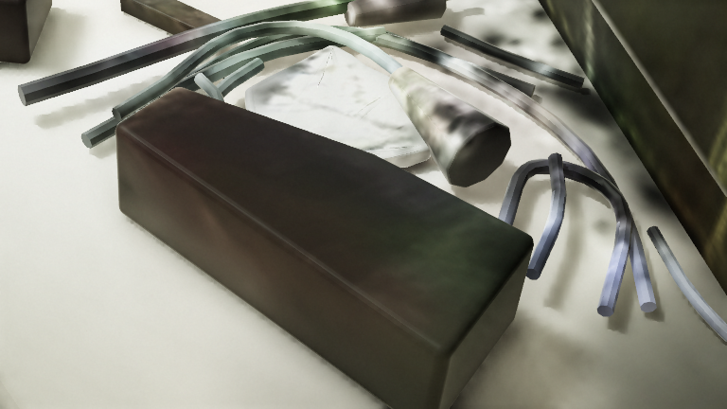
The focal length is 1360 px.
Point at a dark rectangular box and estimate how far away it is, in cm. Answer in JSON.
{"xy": [314, 237], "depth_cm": 46.6}
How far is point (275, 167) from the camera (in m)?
0.489
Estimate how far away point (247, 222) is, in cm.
47.1
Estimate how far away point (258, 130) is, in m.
0.502
